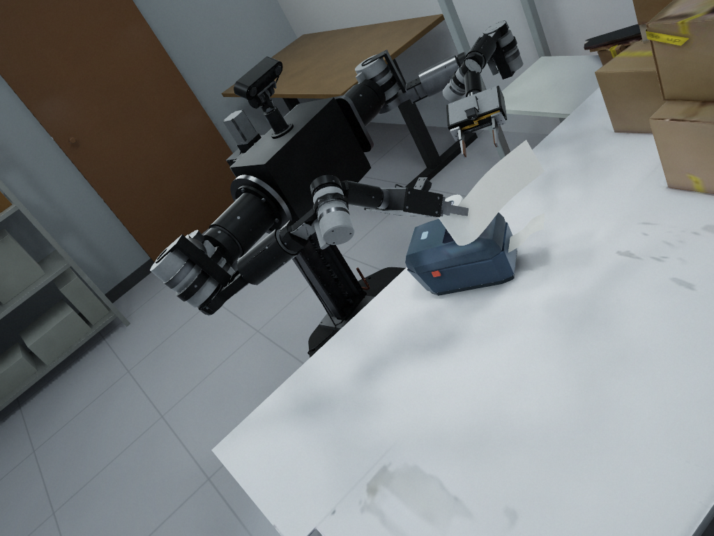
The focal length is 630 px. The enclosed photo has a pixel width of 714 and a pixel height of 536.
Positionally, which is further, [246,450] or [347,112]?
[347,112]

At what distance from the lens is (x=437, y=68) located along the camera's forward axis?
2.014 meters

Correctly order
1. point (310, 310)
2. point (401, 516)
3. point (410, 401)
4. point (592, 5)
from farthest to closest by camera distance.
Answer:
point (310, 310) → point (592, 5) → point (410, 401) → point (401, 516)

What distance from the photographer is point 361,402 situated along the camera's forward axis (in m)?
1.364

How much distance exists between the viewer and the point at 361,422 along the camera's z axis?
1.318 m

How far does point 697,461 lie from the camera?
0.938m

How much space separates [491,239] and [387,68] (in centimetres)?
90.0

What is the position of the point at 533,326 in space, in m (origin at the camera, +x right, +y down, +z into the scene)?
(0.362, 0.120, 1.302)

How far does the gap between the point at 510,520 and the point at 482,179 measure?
2.114 feet

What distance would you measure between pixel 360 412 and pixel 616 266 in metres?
0.617

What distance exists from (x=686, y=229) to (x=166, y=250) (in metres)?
1.052

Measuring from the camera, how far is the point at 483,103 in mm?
1583

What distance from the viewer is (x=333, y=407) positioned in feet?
4.564

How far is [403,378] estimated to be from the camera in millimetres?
1360

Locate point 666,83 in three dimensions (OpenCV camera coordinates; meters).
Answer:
(0.656, -0.391, 1.340)

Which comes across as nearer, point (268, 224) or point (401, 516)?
point (401, 516)

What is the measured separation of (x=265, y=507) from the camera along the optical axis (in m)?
1.262
